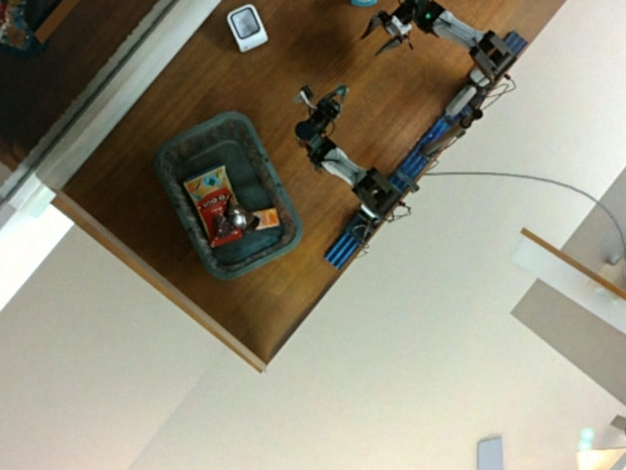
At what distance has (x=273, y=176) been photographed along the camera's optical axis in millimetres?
4290

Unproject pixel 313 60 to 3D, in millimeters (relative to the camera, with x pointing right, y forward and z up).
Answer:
(1, 4587, 527)

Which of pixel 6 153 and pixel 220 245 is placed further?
pixel 220 245

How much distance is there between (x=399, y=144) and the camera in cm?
458.3

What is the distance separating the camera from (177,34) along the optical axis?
4364mm

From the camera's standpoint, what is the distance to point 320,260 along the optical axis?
14.943ft

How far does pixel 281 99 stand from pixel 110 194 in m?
0.591

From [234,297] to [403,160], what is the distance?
65.9cm

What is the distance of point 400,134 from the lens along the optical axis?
15.042 feet

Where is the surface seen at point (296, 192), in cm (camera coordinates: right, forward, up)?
(-4.9, 456.3, 12.7)

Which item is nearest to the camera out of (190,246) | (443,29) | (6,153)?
(6,153)

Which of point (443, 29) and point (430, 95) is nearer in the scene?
point (443, 29)

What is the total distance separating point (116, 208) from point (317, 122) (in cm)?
69.4

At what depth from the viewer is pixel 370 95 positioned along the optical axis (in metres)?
4.588

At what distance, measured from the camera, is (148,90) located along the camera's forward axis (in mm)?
4562

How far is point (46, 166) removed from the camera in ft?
13.717

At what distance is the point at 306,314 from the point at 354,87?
0.701m
